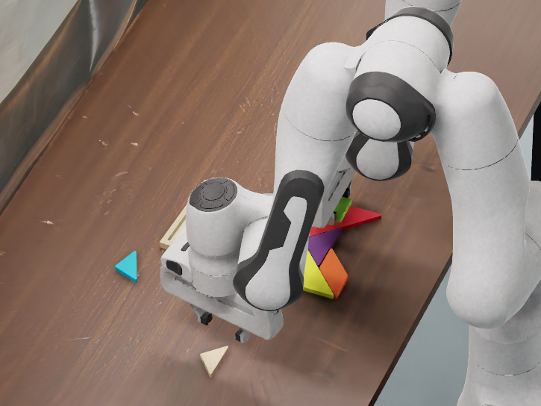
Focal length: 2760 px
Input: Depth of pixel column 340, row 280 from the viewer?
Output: Approximately 14.1 ft.
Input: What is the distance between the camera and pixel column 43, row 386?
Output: Approximately 13.7 ft.
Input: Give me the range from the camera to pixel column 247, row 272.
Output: Approximately 12.8 ft.
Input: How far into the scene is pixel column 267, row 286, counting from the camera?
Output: Approximately 12.8 ft.
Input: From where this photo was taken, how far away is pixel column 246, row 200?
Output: Approximately 12.9 ft.
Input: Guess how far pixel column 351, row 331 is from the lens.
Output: Approximately 13.9 ft.
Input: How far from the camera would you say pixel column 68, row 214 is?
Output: Approximately 14.5 ft.
